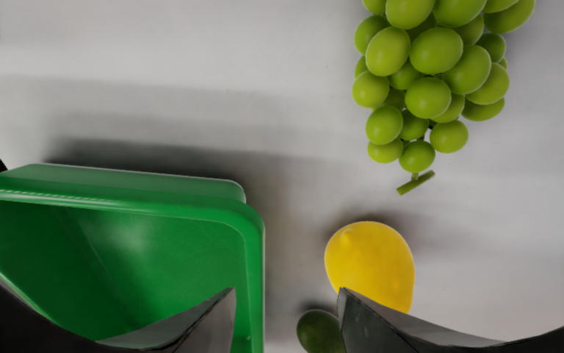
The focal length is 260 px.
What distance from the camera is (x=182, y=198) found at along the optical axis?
6.67 inches

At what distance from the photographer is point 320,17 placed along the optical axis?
0.15 meters

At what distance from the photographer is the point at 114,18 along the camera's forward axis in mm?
164

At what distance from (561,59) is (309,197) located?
186mm

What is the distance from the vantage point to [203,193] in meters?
0.20

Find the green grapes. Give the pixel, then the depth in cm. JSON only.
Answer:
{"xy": [396, 62], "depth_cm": 11.1}

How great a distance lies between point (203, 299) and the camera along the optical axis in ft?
1.20

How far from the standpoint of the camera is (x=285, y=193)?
238 millimetres

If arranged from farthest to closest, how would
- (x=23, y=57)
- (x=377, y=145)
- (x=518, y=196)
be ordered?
(x=518, y=196) → (x=23, y=57) → (x=377, y=145)

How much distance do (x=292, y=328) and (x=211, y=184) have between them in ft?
0.99

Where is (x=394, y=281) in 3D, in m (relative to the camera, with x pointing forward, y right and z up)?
(0.196, 0.085, -0.079)

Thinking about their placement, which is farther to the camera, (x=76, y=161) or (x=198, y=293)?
(x=198, y=293)

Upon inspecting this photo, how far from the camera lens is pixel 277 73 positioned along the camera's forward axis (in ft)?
0.57

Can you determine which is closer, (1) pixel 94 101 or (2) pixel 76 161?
(1) pixel 94 101

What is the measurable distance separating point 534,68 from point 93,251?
446 millimetres

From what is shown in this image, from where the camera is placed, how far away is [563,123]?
0.581 feet

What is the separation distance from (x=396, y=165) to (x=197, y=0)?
0.18m

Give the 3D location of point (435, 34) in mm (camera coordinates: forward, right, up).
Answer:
(103, 60, 56)
